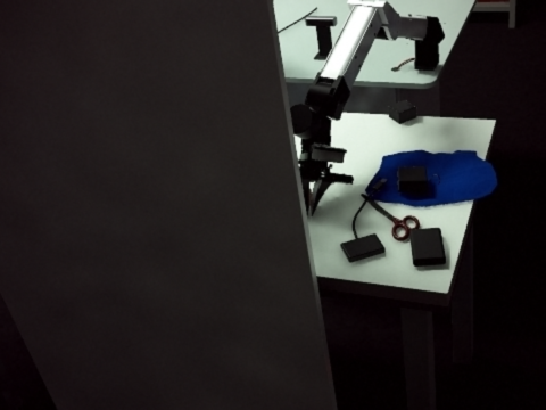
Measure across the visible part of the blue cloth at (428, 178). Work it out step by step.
True size ≈ 25.2 cm
Endpoints: (373, 178), (496, 178)
Size in pixels = 496 − 373 = 123 px
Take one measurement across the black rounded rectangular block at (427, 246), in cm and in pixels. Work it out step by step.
True size ≈ 5.7 cm
Endpoints: (412, 248), (443, 245)
Size in pixels = √((443 − 412)² + (248 − 245)²) = 31 px
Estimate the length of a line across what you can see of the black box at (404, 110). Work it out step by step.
True size ≈ 6.6 cm
Endpoints: (389, 117), (415, 106)
Size in pixels = √((415 − 389)² + (117 − 106)²) = 28 px
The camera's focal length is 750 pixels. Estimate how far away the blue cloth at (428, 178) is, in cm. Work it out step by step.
Depth = focal length × true size ÷ size in pixels = 750 × 25.2 ÷ 123 = 153.7 cm
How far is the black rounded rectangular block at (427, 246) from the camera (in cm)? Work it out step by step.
Depth = focal length × true size ÷ size in pixels = 750 × 5.7 ÷ 31 = 137.9 cm
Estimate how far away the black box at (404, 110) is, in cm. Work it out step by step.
Depth = focal length × true size ÷ size in pixels = 750 × 6.6 ÷ 28 = 176.8 cm
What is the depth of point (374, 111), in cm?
219.6
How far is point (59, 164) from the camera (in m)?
1.416
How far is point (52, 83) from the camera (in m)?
1.299
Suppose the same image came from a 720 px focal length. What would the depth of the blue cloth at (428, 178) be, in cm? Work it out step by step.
Depth = focal length × true size ÷ size in pixels = 720 × 25.2 ÷ 123 = 147.5 cm
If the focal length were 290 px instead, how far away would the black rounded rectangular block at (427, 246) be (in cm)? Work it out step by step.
Depth = focal length × true size ÷ size in pixels = 290 × 5.7 ÷ 31 = 53.3 cm
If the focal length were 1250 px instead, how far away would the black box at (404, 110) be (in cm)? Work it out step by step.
Depth = focal length × true size ÷ size in pixels = 1250 × 6.6 ÷ 28 = 294.6 cm
